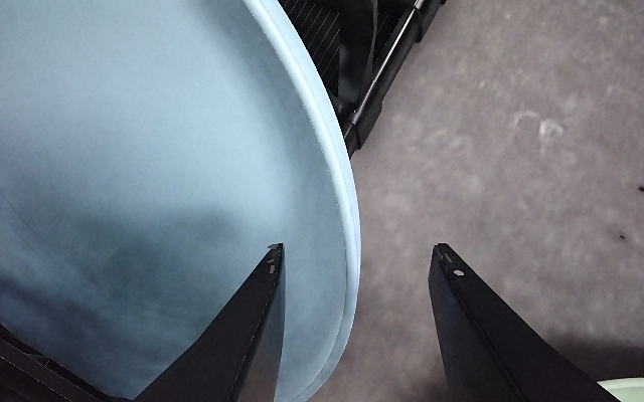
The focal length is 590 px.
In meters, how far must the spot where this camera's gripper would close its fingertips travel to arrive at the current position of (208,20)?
0.069

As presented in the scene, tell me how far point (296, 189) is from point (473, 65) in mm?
153

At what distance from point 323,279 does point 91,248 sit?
101 millimetres

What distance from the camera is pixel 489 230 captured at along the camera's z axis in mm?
252

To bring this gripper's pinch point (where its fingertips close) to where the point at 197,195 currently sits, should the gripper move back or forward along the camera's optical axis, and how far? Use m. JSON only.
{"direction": "forward", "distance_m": 0.042}

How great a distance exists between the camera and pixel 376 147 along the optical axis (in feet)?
0.881

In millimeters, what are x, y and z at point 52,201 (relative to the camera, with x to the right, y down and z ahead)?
(-98, 0, 216)

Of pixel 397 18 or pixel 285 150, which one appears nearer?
pixel 285 150

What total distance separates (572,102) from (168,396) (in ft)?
0.775

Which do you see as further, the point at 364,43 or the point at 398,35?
the point at 398,35

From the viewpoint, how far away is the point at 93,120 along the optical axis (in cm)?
18.3

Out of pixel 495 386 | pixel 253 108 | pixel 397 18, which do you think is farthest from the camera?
pixel 397 18

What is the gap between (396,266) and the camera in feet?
0.821

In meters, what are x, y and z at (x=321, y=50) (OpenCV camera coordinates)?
(0.000, -0.070, 0.275)

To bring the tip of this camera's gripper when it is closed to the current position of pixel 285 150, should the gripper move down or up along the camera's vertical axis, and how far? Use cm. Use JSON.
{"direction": "up", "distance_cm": 2.8}

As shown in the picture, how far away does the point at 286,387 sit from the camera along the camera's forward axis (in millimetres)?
182

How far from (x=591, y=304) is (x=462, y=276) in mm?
145

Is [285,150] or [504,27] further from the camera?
[504,27]

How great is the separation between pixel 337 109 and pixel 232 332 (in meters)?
0.157

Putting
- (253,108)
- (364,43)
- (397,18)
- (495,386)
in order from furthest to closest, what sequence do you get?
1. (397,18)
2. (364,43)
3. (253,108)
4. (495,386)

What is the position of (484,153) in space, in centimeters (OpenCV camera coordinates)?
(7.2, -2.1, 26.3)

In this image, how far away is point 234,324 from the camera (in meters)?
0.106

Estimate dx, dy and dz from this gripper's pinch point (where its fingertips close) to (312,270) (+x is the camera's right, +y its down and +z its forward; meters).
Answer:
(-0.011, 0.006, 0.033)

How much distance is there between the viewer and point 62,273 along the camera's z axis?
0.780 ft

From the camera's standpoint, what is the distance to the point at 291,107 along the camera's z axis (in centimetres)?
14.5

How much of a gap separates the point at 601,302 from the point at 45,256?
224 millimetres

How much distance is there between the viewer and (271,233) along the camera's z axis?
0.571ft
